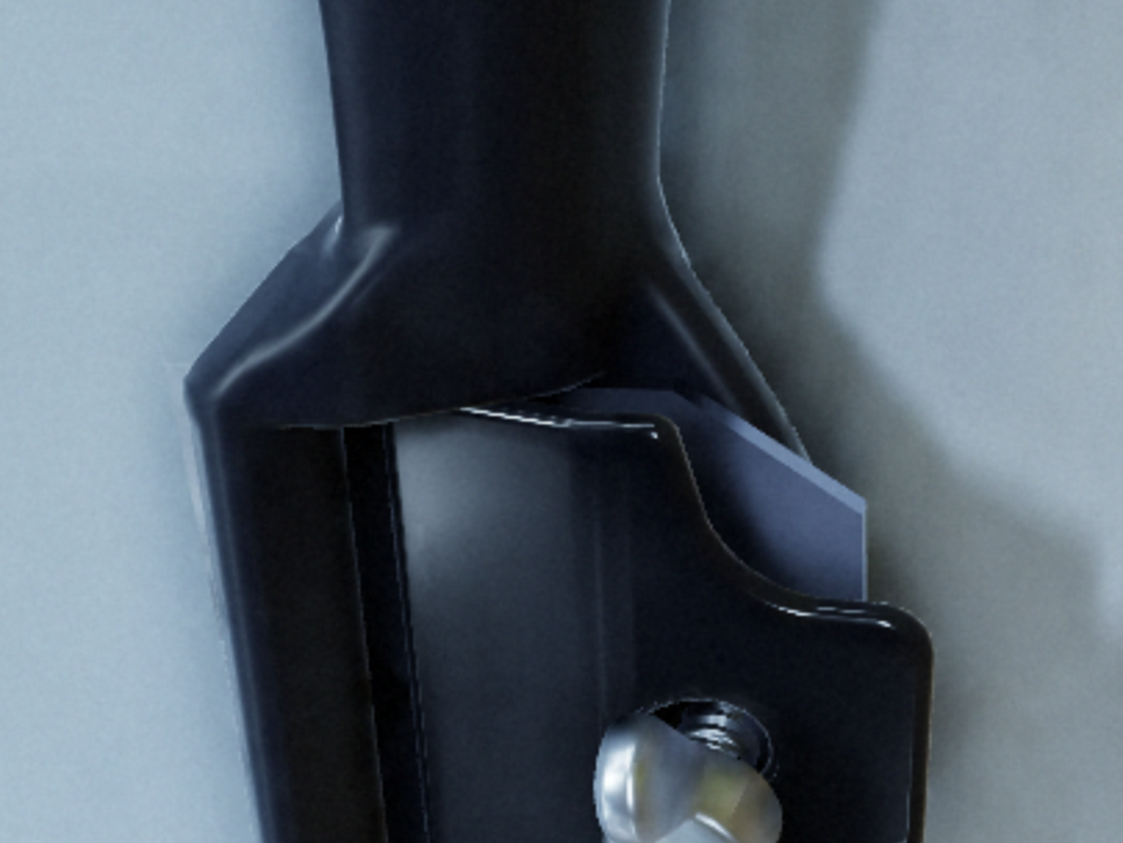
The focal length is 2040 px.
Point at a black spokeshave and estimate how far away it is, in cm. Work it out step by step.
Pixel: (522, 406)
Opposite edges: (214, 612), (862, 498)
Apparent size = √((862 − 214)² + (612 − 498)²) = 658 px
Real size ≈ 3.7 cm
Depth = focal length × real size / apparent size = 2040 × 3.7 / 658 = 11.5 cm
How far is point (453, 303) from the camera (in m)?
0.11
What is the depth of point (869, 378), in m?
0.12
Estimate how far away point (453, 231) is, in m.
0.10
